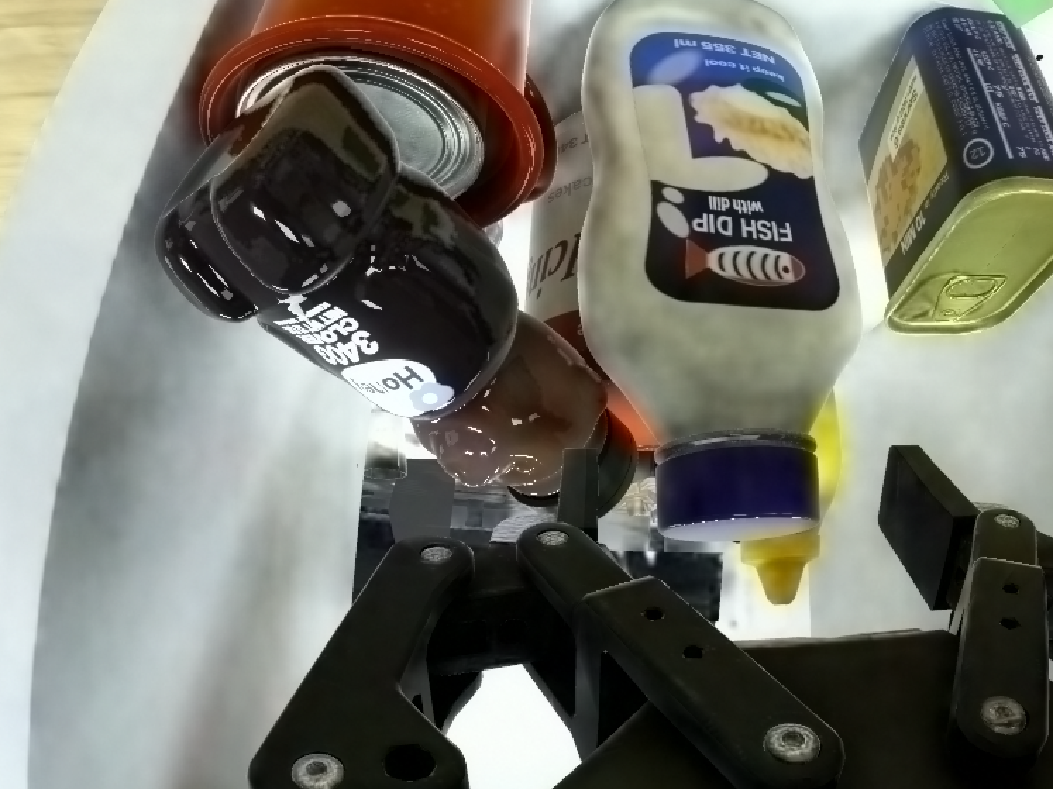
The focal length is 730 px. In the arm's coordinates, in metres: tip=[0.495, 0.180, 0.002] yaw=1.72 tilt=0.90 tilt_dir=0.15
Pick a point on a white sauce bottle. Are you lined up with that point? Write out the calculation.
White sauce bottle: pixel (699, 76)
Going straight down, the gripper lands at: (739, 455)
Offset right in the image: about -0.004 m
Offset up in the image: about 0.009 m
Image right, in the arm's axes = (cos(yaw), sin(yaw)) = (cos(1.72), sin(1.72)) = (-0.149, 0.989)
Image up, in the arm's axes = (-sin(yaw), cos(yaw)) = (-0.989, -0.149)
Move = offset right * image right + offset up * image up = -0.004 * (-0.149, 0.989) + 0.009 * (-0.989, -0.149) = (-0.008, -0.005) m
New position = tip + move = (0.495, 0.180) + (-0.008, -0.005) = (0.487, 0.175) m
Length of the move = sqrt((-0.008)^2 + (-0.005)^2) = 0.009 m
Lined up (within 0.02 m)? 0.009 < 0.02, so yes
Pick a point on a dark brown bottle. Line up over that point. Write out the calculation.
Dark brown bottle: pixel (513, 396)
Going straight down, the gripper lands at: (739, 455)
Offset right in the image: about -0.054 m
Offset up in the image: about -0.005 m (measured parallel to the ground, though from here the point appears above the landing spot)
Image right, in the arm's axes = (cos(yaw), sin(yaw)) = (cos(1.72), sin(1.72)) = (-0.149, 0.989)
Image up, in the arm's axes = (-sin(yaw), cos(yaw)) = (-0.989, -0.149)
Move = offset right * image right + offset up * image up = -0.054 * (-0.149, 0.989) + (-0.005) * (-0.989, -0.149) = (0.013, -0.053) m
New position = tip + move = (0.495, 0.180) + (0.013, -0.053) = (0.508, 0.127) m
Length of the move = sqrt(0.013^2 + (-0.053)^2) = 0.055 m
Already lined up (within 0.02 m)? 0.055 >= 0.02, so no
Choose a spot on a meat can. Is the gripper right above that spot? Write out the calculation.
Meat can: pixel (956, 113)
Going straight down, the gripper lands at: (739, 455)
Offset right in the image: about 0.078 m
Offset up in the image: about 0.008 m
Image right, in the arm's axes = (cos(yaw), sin(yaw)) = (cos(1.72), sin(1.72)) = (-0.149, 0.989)
Image up, in the arm's axes = (-sin(yaw), cos(yaw)) = (-0.989, -0.149)
Move = offset right * image right + offset up * image up = 0.078 * (-0.149, 0.989) + 0.008 * (-0.989, -0.149) = (-0.020, 0.076) m
New position = tip + move = (0.495, 0.180) + (-0.020, 0.076) = (0.475, 0.256) m
Length of the move = sqrt((-0.020)^2 + 0.076^2) = 0.079 m
Lined up (within 0.02 m)? 0.079 >= 0.02, so no
